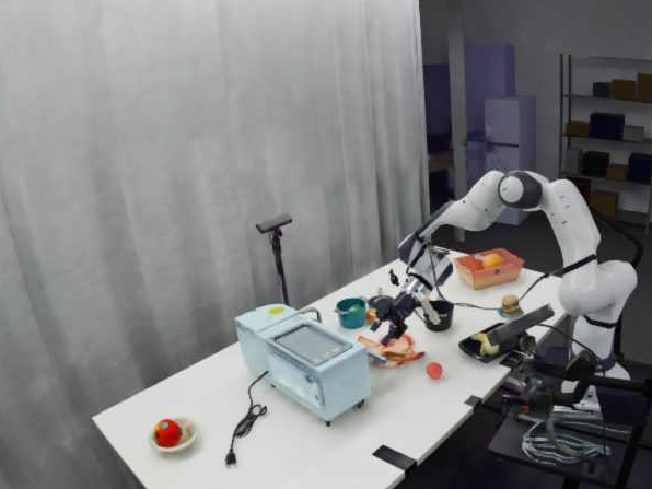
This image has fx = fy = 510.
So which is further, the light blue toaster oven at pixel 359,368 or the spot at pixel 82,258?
The spot at pixel 82,258

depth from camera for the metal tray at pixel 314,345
1.46 m

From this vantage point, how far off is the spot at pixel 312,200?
2.17 m

